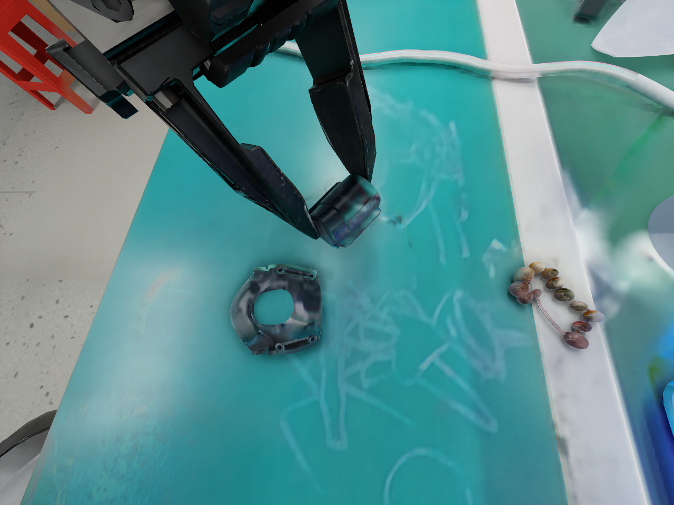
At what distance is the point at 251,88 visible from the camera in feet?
0.645

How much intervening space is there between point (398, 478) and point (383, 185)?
182 mm

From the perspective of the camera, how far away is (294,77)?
0.197 metres

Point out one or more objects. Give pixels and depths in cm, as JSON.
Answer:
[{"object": "white cord", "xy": [598, 69], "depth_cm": 15.5}, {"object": "brown bead string", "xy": [517, 286], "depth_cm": 12.0}, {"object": "black motor barrel", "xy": [331, 211], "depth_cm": 9.8}]

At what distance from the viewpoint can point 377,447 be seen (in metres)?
0.110

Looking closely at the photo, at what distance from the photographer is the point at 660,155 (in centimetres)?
15.2

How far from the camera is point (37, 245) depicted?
1038mm

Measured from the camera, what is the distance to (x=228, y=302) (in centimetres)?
13.9

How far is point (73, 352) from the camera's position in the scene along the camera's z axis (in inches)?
34.24

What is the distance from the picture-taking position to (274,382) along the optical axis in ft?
0.403

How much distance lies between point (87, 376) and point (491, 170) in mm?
324

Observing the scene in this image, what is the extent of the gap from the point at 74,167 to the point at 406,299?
6.549 ft

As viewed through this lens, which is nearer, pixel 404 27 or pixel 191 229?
pixel 191 229

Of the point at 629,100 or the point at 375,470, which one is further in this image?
the point at 629,100

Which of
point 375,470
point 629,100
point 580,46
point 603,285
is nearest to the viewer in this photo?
point 375,470

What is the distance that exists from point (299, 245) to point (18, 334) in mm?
1684

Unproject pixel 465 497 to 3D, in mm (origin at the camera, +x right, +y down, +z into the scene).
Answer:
(67, 127, 102)

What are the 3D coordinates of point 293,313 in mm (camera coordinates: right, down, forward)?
(-30, 42, 133)
